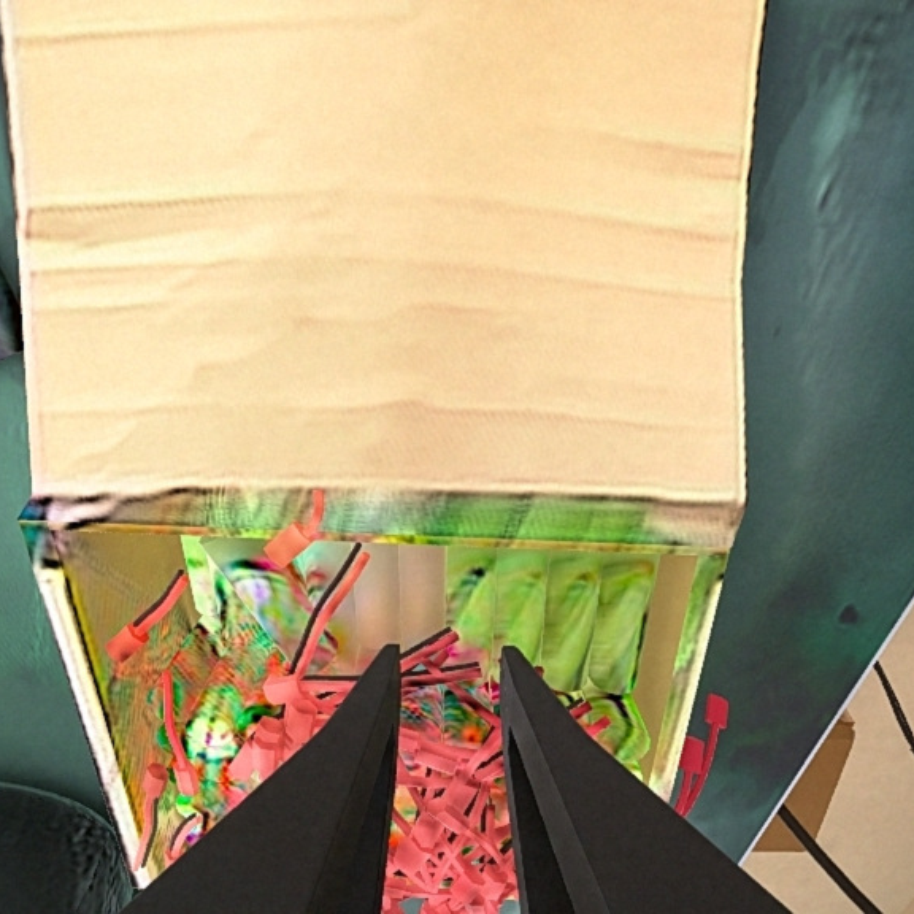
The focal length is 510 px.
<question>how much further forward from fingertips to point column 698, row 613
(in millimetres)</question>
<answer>17 millimetres</answer>
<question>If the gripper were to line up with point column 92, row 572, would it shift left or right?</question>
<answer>left</answer>
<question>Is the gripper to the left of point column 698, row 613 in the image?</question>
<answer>yes</answer>
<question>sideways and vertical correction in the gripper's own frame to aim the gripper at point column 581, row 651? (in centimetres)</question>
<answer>right 4 centimetres, down 2 centimetres</answer>
